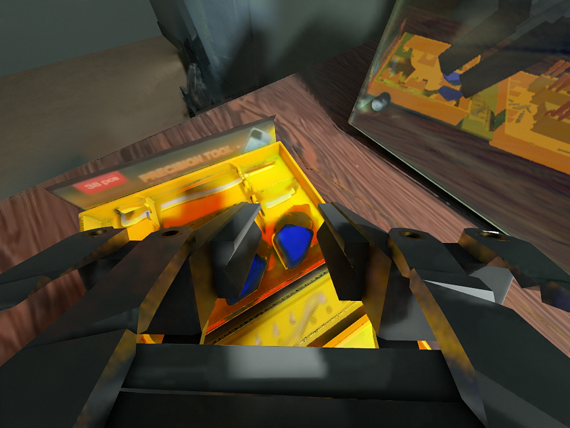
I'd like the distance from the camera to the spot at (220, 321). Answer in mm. 93 mm
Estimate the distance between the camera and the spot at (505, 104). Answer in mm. 100 mm
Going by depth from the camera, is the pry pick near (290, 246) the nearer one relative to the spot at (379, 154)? yes
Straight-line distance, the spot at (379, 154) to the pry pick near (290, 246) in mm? 137 mm
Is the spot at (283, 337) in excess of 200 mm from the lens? no
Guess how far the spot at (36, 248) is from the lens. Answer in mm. 124 mm
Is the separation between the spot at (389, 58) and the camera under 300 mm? yes
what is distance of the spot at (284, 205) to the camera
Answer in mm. 141 mm
